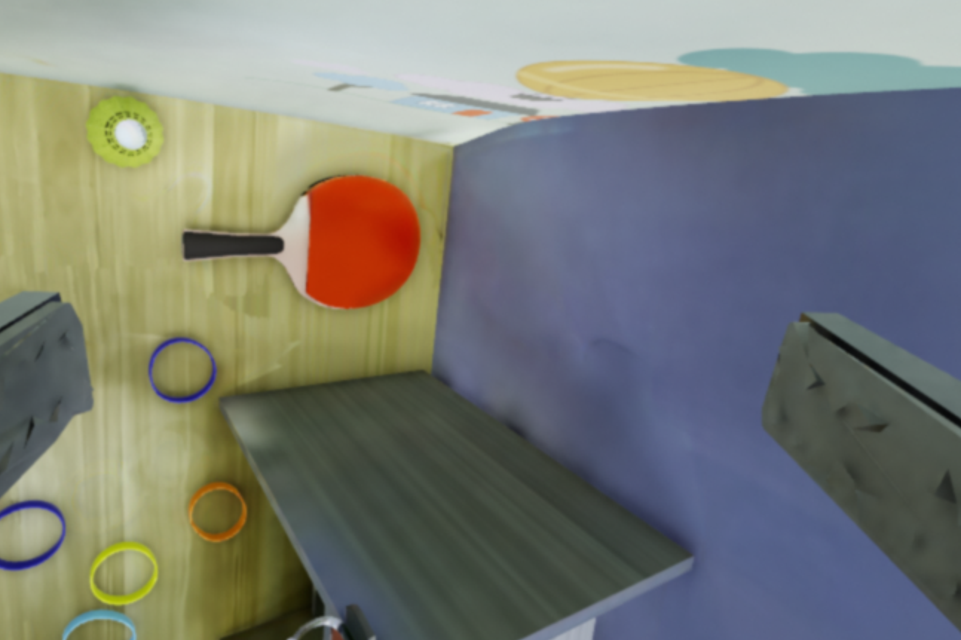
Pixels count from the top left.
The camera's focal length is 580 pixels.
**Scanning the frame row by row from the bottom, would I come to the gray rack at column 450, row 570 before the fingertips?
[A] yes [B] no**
[A]

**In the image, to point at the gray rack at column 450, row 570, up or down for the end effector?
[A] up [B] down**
[B]

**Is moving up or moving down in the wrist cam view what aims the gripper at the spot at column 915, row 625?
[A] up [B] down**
[B]

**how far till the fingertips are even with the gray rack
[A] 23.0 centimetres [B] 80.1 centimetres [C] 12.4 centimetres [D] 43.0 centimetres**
[A]

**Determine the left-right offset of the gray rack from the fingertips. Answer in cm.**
1.3 centimetres to the right

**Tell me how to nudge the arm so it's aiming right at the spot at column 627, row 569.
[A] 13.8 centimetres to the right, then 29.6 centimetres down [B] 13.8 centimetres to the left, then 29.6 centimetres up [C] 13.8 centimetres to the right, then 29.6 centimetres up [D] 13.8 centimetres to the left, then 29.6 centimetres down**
[A]

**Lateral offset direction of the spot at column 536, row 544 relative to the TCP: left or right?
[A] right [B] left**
[A]

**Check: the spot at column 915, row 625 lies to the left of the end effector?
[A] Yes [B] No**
[B]

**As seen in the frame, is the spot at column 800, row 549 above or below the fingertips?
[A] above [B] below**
[B]

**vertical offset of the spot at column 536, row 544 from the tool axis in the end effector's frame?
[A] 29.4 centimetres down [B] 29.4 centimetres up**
[A]

